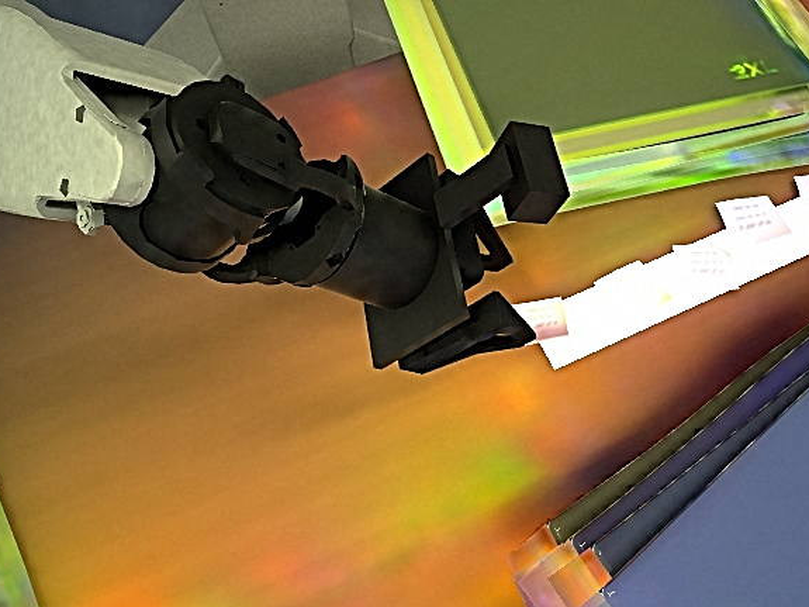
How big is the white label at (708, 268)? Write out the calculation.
Actual size: about 4.3 cm
Opposite edges: (676, 268), (734, 268)
Size in pixels = 734 - 676 = 58 px
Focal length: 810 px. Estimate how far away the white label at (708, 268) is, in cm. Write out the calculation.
Distance from the camera = focal length * actual size / size in pixels = 810 * 4.3 / 58 = 60.1 cm
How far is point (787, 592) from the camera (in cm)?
41.9
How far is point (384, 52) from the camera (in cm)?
144.3
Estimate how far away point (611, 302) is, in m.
0.59
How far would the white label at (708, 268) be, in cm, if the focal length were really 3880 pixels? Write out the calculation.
Distance from the camera = focal length * actual size / size in pixels = 3880 * 4.3 / 58 = 287.7 cm
